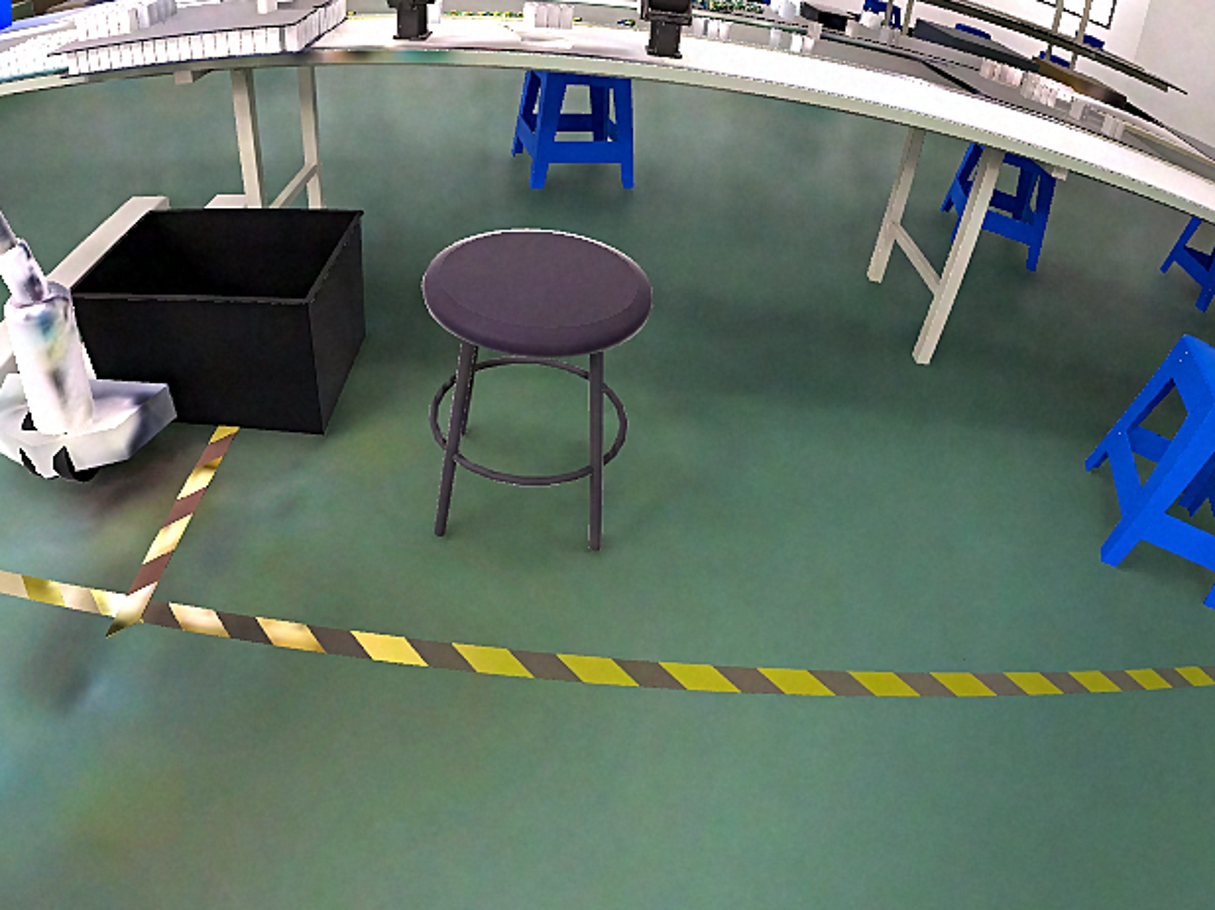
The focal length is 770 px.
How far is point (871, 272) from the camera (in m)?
2.198
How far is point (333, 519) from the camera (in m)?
1.397
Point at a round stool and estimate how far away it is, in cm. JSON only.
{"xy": [502, 305], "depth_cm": 108.7}
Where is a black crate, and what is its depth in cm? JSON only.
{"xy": [274, 321], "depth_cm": 137.5}
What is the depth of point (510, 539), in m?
1.377
